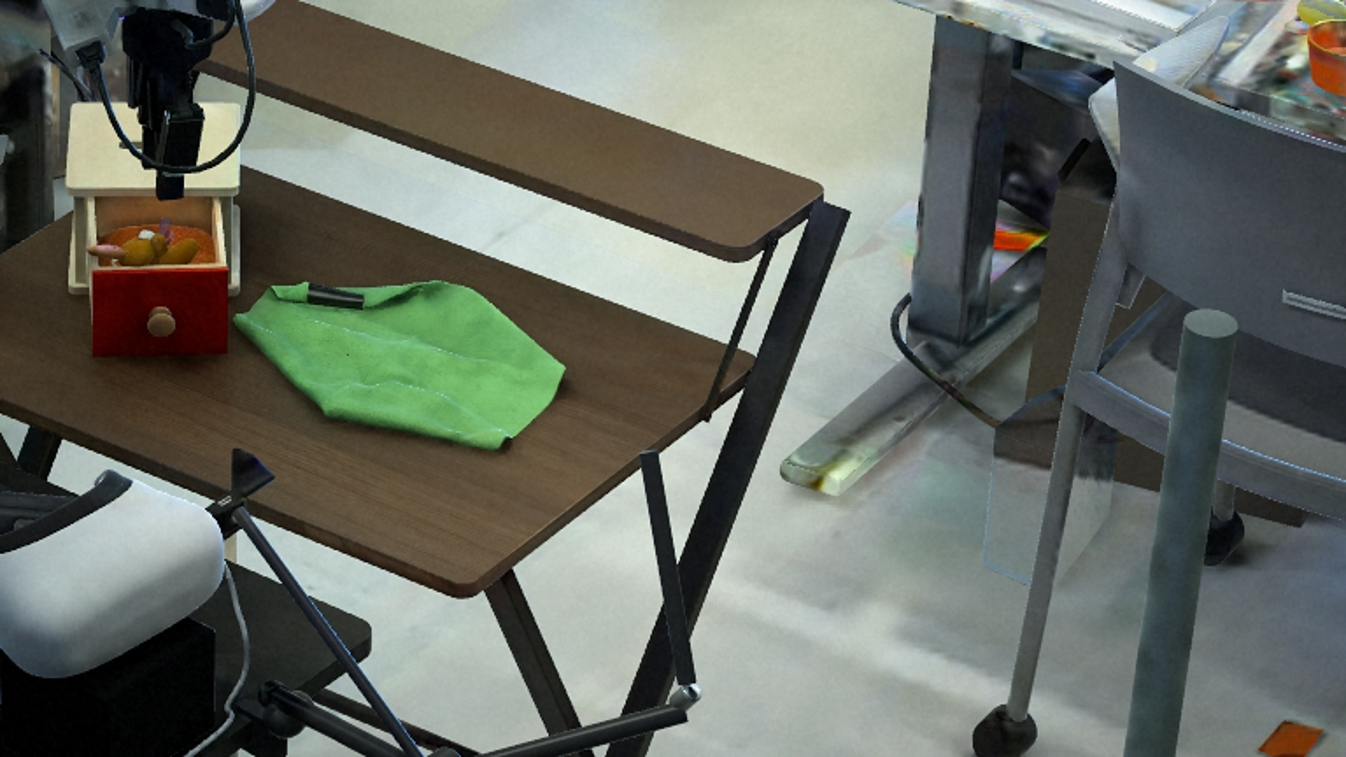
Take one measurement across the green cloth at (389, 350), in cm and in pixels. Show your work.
Actual span ≈ 29.5 cm
Edges: (233, 319), (558, 384)
Apparent span = √((558 − 233)² + (384 − 319)²) = 331 px
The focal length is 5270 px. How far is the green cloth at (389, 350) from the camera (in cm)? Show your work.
Depth = focal length × actual span / apparent span = 5270 × 29.5 / 331 = 469.7 cm
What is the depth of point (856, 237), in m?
6.161
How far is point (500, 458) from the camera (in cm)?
438.4
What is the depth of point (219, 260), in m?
4.465
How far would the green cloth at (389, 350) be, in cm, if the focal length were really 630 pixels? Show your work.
Depth = focal length × actual span / apparent span = 630 × 29.5 / 331 = 56.1 cm
